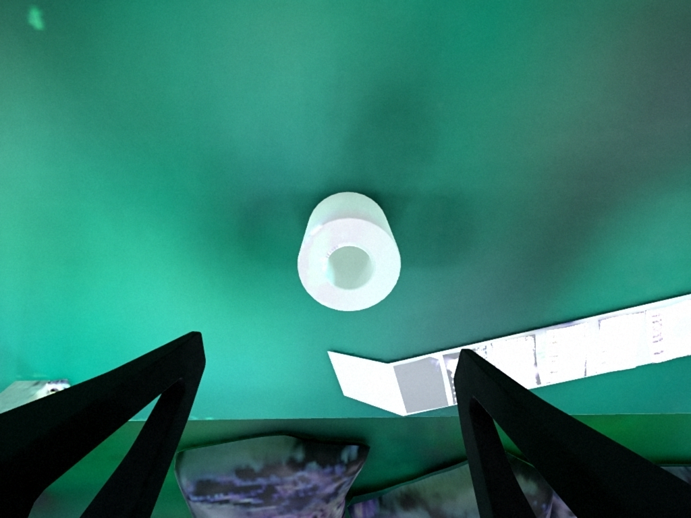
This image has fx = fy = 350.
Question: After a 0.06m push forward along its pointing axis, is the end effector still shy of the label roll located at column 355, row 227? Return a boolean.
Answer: True

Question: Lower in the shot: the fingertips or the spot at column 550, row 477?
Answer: The spot at column 550, row 477.

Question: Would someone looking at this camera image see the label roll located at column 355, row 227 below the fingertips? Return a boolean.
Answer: False.

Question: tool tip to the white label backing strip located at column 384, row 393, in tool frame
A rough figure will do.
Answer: Right by 0.04m / down by 0.17m / forward by 0.13m.

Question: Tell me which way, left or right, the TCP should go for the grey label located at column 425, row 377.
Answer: Right.

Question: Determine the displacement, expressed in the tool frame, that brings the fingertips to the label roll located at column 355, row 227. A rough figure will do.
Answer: Right by 0.01m / up by 0.01m / forward by 0.09m.

